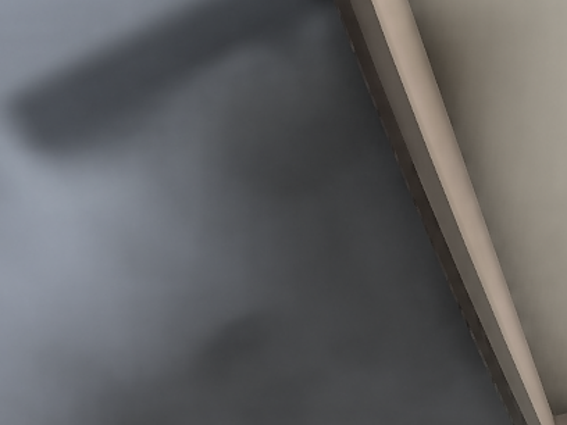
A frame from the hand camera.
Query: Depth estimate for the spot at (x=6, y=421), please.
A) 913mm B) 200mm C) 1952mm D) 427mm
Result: B
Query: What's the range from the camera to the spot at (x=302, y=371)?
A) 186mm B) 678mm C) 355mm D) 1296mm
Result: A
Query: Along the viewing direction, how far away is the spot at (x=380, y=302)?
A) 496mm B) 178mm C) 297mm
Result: B
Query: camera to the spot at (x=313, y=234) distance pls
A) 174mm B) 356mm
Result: A
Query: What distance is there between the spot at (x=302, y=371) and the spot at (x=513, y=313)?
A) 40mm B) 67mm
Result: A
